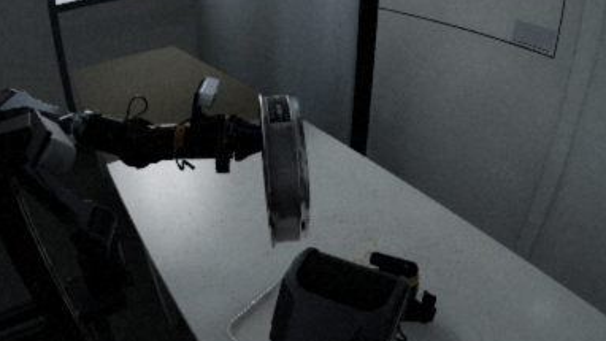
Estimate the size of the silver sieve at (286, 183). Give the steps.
Real span ≈ 18.3 cm
Edges: (279, 95), (291, 240)
Span in pixels = sqrt((291 - 279)^2 + (240 - 95)^2) = 145 px
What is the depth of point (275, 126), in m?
0.469
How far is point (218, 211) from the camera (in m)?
1.008
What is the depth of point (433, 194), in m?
1.602
